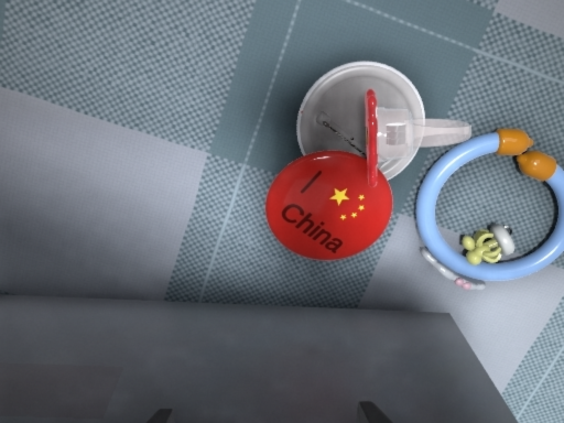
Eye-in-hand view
Q1. depth from camera for the red round badge at pixel (329, 197)
A1. Looks like 17.1 cm.

Q2. How far from the camera would you say the light blue bangle at pixel (531, 167) is?
A2. Its depth is about 17.2 cm.

Q3. What's the as-the-crow-flies distance from the red round badge at pixel (329, 197) to the red clear trinket at pixel (403, 134)?
A3. About 3.4 cm apart.

Q4. I want to know how far the light blue bangle at pixel (531, 167) is from the small yellow green charm at pixel (502, 237).
A4. Roughly 2.6 cm in a straight line.

Q5. I want to know how far the surface at (215, 139) is from the camera.
A5. Roughly 17.4 cm from the viewpoint.

Q6. Need depth of the red clear trinket at pixel (403, 134) from the camera.
A6. Estimated at 15.1 cm.

Q7. What's the distance from my viewpoint to the small yellow green charm at pixel (502, 237)?
A7. It's about 17.8 cm away.

Q8. For this image, determine the depth of the surface at (221, 288).
A8. Close to 19.5 cm.

